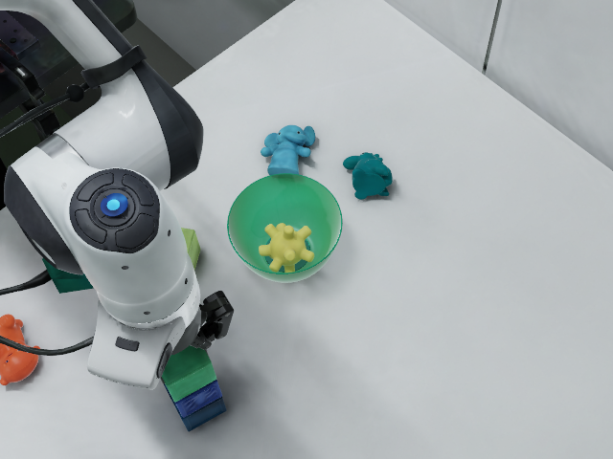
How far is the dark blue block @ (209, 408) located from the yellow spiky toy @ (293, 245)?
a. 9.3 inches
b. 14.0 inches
a.
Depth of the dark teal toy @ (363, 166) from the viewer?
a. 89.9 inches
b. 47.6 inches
b.
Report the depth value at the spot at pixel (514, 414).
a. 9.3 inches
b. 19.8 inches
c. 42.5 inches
c.
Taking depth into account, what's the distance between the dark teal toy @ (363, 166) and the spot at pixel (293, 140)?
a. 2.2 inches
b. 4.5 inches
b.
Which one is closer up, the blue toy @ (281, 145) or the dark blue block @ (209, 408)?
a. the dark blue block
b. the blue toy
a.
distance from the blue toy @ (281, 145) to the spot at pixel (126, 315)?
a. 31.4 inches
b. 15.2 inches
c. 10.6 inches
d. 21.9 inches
d.
